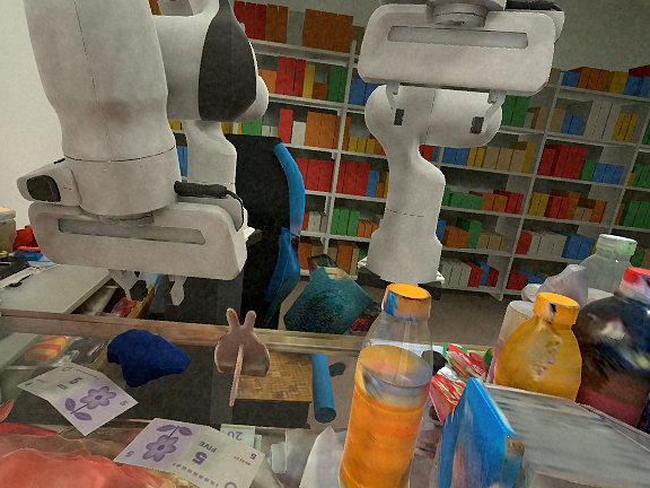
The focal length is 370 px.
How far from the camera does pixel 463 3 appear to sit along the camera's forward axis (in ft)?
1.241

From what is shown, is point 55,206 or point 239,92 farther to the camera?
point 239,92

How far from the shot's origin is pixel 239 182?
1559 mm

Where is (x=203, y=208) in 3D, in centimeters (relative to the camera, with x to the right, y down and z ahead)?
(-10.8, -3.1, 31.8)

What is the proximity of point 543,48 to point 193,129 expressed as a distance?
664mm

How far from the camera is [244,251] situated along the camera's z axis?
1.184ft

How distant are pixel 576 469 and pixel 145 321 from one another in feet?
1.911

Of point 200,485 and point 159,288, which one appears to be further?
point 159,288

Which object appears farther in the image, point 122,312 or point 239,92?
point 122,312

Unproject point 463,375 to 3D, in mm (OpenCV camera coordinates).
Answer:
(179, 172, 490)

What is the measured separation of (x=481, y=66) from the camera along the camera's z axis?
399mm

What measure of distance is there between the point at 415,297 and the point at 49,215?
33.2 cm

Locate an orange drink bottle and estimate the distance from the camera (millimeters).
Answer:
(391, 432), 300 millimeters

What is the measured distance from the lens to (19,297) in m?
0.952

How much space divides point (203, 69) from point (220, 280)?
592mm

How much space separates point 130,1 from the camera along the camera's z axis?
24.4 cm

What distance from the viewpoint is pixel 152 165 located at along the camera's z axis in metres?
0.291

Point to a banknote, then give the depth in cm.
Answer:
(190, 462), 34.2 cm

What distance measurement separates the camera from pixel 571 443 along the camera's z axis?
258 mm
